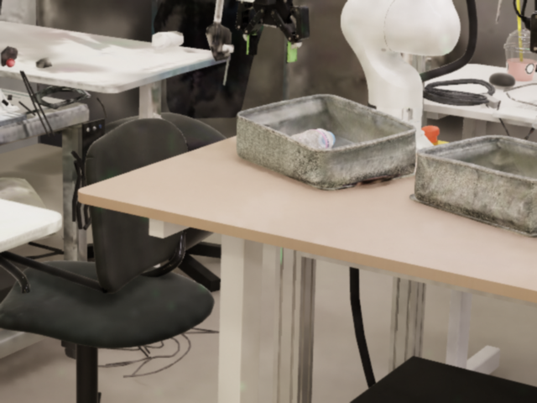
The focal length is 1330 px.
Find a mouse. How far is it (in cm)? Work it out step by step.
Pixel: (499, 80)
Edges: (489, 79), (514, 79)
Apparent span = 514 - 489 = 25 px
True span ≈ 6.7 cm
Distance = focal length × true span / apparent span = 1330 × 6.7 / 25 = 356.4 cm
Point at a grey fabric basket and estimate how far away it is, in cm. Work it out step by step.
Pixel: (357, 128)
Edges: (236, 142), (415, 142)
Apparent span = 415 - 236 = 179 px
True span ≈ 33.1 cm
Distance = focal length × true span / apparent span = 1330 × 33.1 / 179 = 245.9 cm
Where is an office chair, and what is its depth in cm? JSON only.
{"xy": [122, 317], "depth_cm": 282.1}
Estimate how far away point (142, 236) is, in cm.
298.5
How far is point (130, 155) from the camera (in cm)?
295.6
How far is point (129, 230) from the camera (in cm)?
294.3
